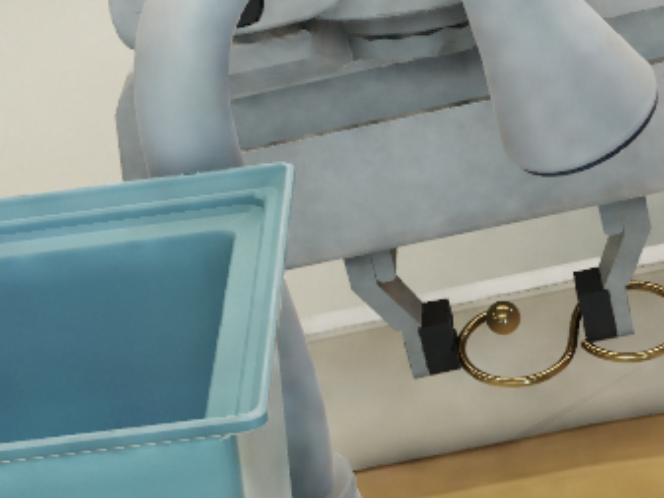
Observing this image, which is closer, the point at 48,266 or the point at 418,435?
the point at 48,266

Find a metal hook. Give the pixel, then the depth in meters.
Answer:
(501, 311), 0.611 meters

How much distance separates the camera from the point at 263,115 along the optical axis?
0.568 m

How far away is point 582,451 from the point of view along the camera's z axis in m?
0.724

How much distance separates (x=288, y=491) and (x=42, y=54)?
6.898 feet

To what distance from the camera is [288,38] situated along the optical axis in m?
0.545

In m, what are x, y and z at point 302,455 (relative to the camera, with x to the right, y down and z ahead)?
(-0.007, 0.049, 0.480)

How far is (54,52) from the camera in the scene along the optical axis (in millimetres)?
2501

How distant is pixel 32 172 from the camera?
2226 millimetres

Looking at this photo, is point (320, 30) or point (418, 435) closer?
point (320, 30)

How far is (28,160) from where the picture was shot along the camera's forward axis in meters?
2.254

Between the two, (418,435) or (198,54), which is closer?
(198,54)

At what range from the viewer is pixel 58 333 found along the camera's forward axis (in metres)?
0.442

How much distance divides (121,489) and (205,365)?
0.278 feet

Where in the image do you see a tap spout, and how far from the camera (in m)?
(544,67), 0.471 m

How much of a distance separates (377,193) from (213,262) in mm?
144

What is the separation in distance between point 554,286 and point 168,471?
359 mm

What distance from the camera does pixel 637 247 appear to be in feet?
1.914

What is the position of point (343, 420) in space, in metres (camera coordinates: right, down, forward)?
(0.004, 0.062, 0.733)
